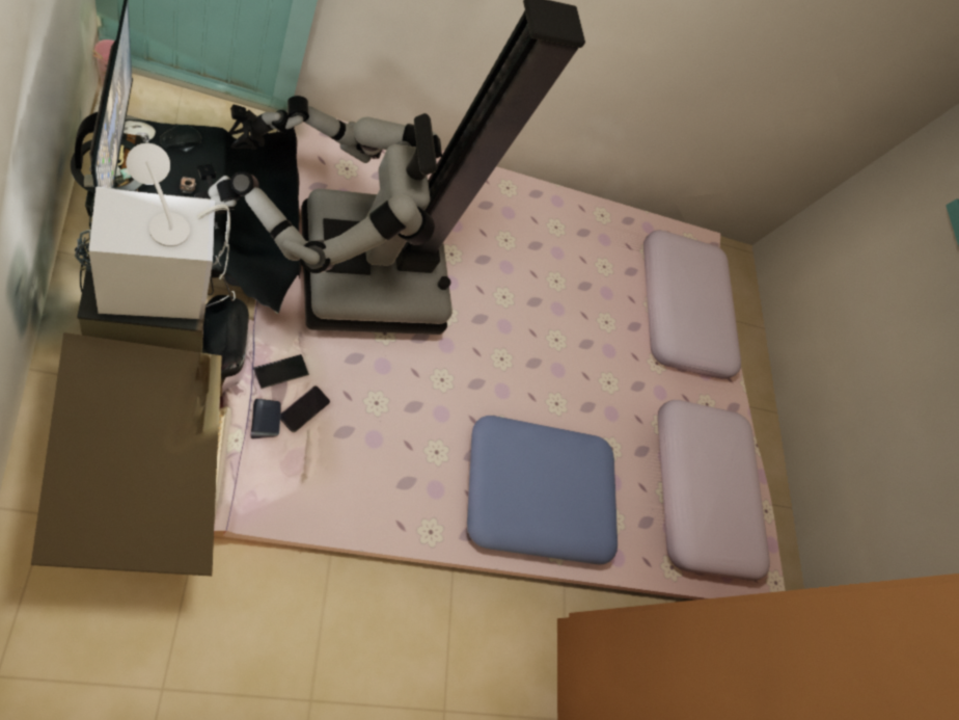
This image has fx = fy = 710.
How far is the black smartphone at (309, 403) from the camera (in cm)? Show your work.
Physical size ≈ 16.2 cm
Edge pixels: (285, 424), (323, 392)
Apparent size = √((323 - 285)² + (424 - 392)²) = 50 px
Depth = focal length · physical size / apparent size = 710 · 16.2 / 50 = 230.0 cm
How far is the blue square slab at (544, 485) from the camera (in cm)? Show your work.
Physical size ≈ 43.5 cm
Edge pixels: (535, 555), (553, 427)
Apparent size = √((553 - 535)² + (555 - 427)²) = 129 px
Depth = focal length · physical size / apparent size = 710 · 43.5 / 129 = 239.4 cm
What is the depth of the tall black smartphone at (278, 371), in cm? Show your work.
Physical size ≈ 16.2 cm
Edge pixels: (257, 378), (305, 364)
Apparent size = √((305 - 257)² + (378 - 364)²) = 50 px
Depth = focal length · physical size / apparent size = 710 · 16.2 / 50 = 230.0 cm
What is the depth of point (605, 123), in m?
2.728
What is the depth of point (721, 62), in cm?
242.8
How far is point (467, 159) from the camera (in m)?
1.866
